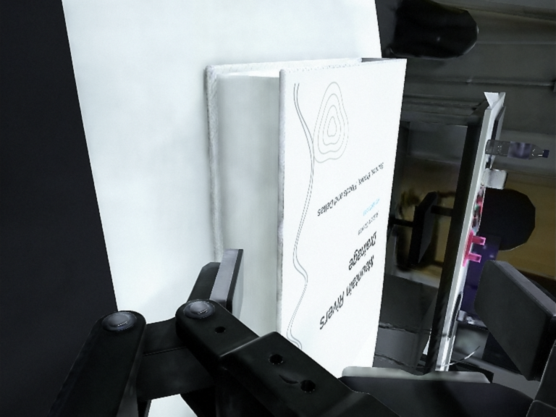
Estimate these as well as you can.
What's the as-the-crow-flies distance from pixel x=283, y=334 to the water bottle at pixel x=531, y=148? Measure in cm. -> roughly 178.2 cm
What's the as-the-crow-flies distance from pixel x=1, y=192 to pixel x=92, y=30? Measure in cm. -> roughly 5.6 cm
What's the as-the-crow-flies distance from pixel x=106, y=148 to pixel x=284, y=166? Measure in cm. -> roughly 6.9 cm
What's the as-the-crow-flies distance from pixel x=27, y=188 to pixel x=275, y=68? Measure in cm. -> roughly 13.9 cm
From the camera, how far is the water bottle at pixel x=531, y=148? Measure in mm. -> Roughly 1651 mm from the viewpoint.
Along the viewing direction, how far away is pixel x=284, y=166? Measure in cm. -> I'd say 17.4 cm.
